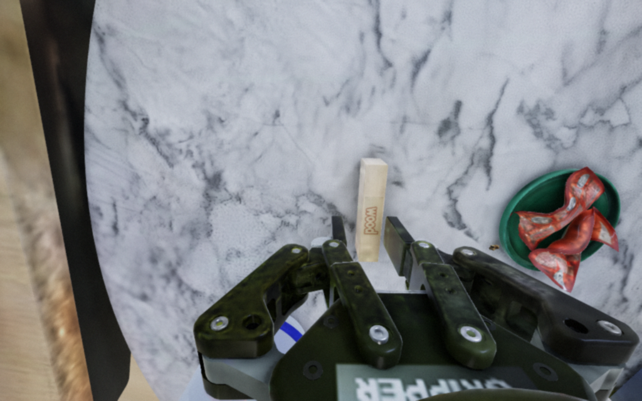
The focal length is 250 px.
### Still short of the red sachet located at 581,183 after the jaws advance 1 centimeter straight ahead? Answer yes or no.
yes

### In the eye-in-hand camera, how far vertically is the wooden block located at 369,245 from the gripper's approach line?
down: 1.8 centimeters

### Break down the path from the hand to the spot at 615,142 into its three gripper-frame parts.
right: 18.7 centimeters, then up: 5.4 centimeters, then forward: 3.3 centimeters

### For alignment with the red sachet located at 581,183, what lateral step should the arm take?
right: 16.3 centimeters

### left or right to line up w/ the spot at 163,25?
left

